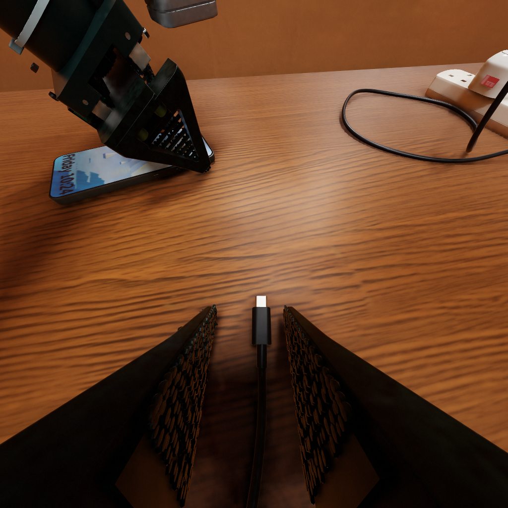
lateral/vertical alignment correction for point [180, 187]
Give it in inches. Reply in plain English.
In the plane perpendicular to the gripper's axis, the tool must move to align with point [180, 187] by 2.8 inches left and 2.5 inches up.
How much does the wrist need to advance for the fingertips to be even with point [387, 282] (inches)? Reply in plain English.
Counting only the direction the gripper points, point [387, 282] is ahead of the jaw tips by 1.1 inches.
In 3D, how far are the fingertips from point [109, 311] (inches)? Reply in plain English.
The separation between the fingertips and point [109, 311] measures 3.8 inches.
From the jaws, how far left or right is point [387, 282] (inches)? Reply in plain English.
To be in line with point [387, 282], the fingertips should slide 4.0 inches right.
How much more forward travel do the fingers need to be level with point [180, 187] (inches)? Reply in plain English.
The forward distance from the fingertips along the gripper's axis to point [180, 187] is 4.4 inches.
